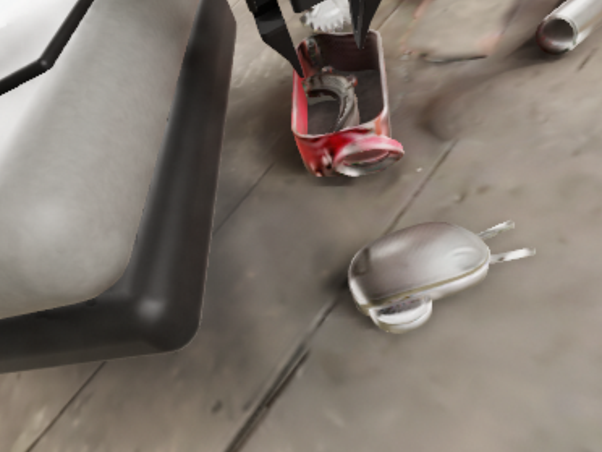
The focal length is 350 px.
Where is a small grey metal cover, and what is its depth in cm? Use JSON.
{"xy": [400, 258], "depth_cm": 24.1}
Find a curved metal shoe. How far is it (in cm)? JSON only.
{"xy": [322, 88], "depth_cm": 38.5}
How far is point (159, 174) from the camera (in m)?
0.272
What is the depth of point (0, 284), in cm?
18.0
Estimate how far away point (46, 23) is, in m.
0.265
